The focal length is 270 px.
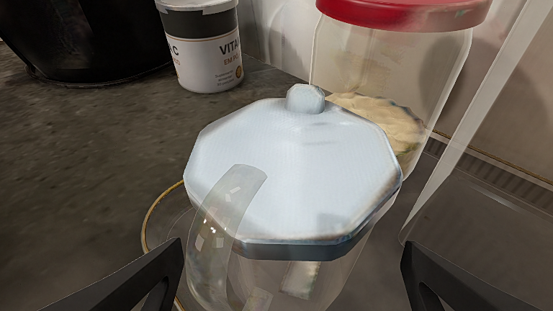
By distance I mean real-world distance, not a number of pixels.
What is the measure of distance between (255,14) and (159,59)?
0.159 metres

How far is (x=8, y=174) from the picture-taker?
0.835 feet

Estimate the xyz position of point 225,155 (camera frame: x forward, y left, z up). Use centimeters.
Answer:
(10.8, 2.0, 0.0)

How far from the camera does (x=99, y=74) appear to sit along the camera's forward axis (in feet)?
1.222

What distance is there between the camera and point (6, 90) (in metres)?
0.372

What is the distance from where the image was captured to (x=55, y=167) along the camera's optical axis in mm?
261

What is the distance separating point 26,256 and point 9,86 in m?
0.316

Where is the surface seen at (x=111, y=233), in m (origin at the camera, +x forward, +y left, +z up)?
(0.208, 0.126, -0.060)

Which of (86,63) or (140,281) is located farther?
(86,63)

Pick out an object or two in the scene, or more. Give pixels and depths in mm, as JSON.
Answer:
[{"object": "white supplement can", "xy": [217, 54], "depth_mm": 329}]

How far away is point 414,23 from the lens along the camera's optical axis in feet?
0.446

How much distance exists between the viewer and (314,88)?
0.128 meters

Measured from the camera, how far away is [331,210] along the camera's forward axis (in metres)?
0.088

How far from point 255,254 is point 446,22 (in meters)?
0.143

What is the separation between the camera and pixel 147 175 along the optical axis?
252 mm

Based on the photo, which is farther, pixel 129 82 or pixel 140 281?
pixel 129 82

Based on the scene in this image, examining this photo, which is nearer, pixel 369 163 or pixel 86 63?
pixel 369 163

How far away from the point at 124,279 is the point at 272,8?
0.385 m
